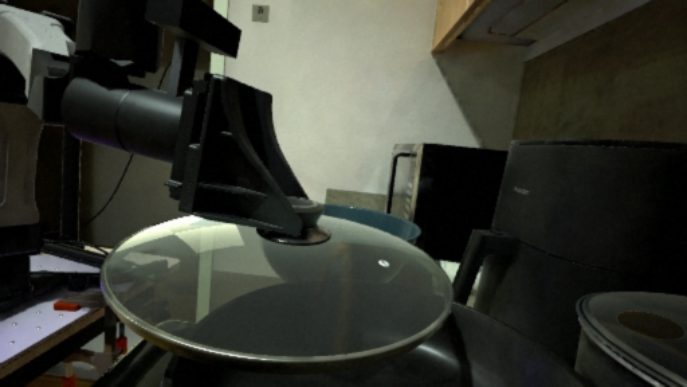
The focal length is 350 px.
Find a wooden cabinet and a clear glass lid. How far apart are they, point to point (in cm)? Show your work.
Wooden cabinet: pixel (447, 24), depth ≈ 96.2 cm
Clear glass lid: pixel (248, 273), depth ≈ 22.1 cm
Offset across the image ≈ 61.7 cm
Depth offset = 96.2 − 22.1 = 74.1 cm
Straight-line distance = √(offset across the image² + depth offset²) = √(61.7² + 74.1²) = 96.4 cm
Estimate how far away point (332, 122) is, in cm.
118.9
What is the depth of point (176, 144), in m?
0.254
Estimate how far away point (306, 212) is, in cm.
26.7
